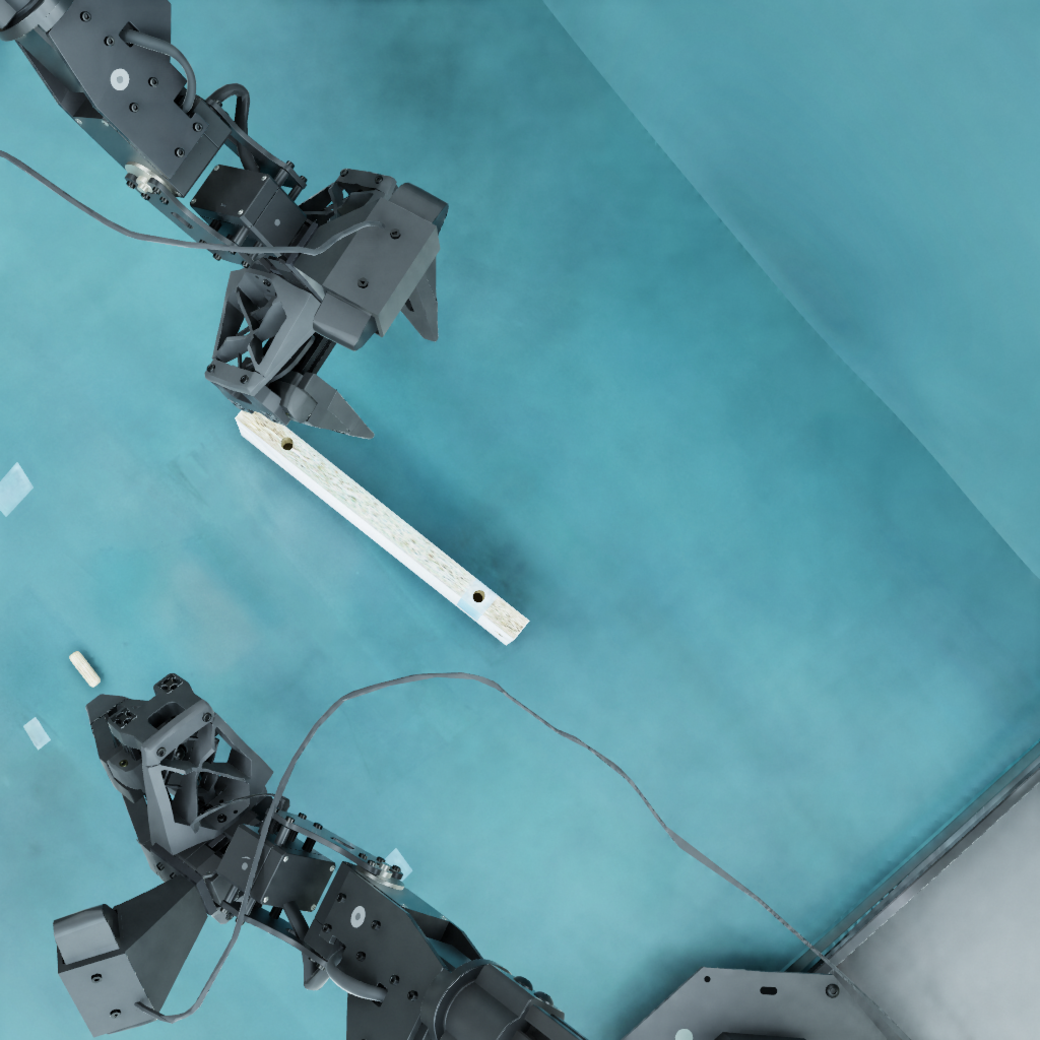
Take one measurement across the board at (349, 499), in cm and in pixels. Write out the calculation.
Actual span ≈ 22.0 cm
Edge pixels: (240, 412), (518, 633)
Span in pixels = √((518 - 240)² + (633 - 412)²) = 355 px
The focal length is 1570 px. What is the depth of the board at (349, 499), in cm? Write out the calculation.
Distance = focal length · actual span / span in pixels = 1570 · 22.0 / 355 = 97.3 cm
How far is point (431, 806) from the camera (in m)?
1.00
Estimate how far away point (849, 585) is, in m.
1.05
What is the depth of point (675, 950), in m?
1.00
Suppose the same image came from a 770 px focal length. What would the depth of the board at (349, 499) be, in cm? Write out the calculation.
Distance = focal length · actual span / span in pixels = 770 · 22.0 / 355 = 47.7 cm
